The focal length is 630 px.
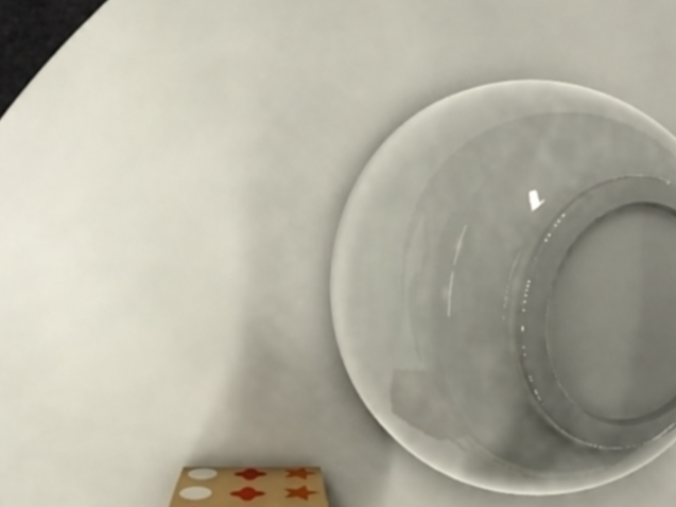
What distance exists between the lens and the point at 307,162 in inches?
8.92

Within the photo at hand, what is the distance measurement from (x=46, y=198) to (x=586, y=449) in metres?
0.20

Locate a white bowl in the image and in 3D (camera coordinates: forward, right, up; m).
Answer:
(555,274), at (0.155, 0.056, -0.005)

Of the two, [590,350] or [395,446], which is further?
[395,446]

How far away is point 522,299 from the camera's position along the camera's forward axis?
15.2cm

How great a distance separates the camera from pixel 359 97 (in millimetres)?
227

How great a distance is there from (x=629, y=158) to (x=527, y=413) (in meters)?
0.07

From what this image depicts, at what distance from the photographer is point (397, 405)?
191mm

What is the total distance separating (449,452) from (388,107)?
0.404 feet

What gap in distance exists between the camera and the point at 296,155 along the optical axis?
226mm

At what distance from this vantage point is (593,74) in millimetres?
237

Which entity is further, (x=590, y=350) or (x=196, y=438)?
(x=196, y=438)

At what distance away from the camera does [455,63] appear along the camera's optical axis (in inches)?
9.09

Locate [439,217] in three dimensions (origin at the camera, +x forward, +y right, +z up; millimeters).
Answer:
(172, 28, 10)

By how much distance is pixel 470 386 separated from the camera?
16.6cm

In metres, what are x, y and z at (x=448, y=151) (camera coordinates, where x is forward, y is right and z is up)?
(0.182, 0.033, 0.030)

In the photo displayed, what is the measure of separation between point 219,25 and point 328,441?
6.37 inches
